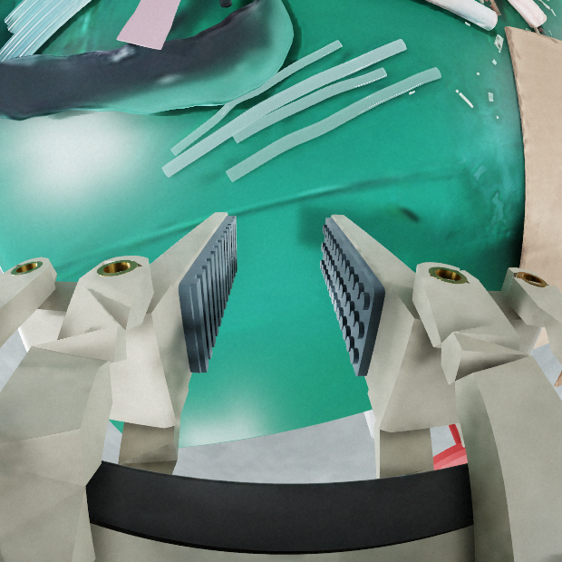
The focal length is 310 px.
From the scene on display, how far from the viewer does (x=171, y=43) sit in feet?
0.302

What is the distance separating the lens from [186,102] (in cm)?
10.7

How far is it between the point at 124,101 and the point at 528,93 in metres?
0.204

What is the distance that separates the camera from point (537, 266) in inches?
6.15

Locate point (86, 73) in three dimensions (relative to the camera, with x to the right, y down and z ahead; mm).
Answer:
(-78, -86, 89)

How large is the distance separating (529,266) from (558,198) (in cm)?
4.9

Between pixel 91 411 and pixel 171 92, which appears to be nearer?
pixel 91 411

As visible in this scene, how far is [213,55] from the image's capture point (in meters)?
0.095

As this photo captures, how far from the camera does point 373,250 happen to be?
0.213 ft

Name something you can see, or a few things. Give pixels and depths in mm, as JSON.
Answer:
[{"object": "translucent plastic strip", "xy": [284, 110], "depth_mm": 121}, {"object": "pale pink strip", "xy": [150, 32], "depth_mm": 78}]

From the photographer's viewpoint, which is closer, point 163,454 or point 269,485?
point 269,485

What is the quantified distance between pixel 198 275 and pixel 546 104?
206 mm

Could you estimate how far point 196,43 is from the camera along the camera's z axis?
9.3 cm

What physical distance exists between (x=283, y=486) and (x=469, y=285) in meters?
0.034

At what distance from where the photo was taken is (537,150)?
4.86 inches

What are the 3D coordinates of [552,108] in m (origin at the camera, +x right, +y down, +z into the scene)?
(0.162, -0.102, 0.113)

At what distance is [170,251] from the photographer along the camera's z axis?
0.061 m
